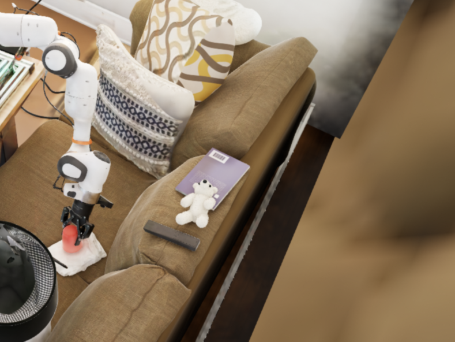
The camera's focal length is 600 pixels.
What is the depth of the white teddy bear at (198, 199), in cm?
191.7
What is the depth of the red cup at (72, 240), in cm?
228.9
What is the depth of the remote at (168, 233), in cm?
194.7
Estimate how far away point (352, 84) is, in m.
3.074
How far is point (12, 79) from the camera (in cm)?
238.8
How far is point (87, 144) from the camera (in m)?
2.217
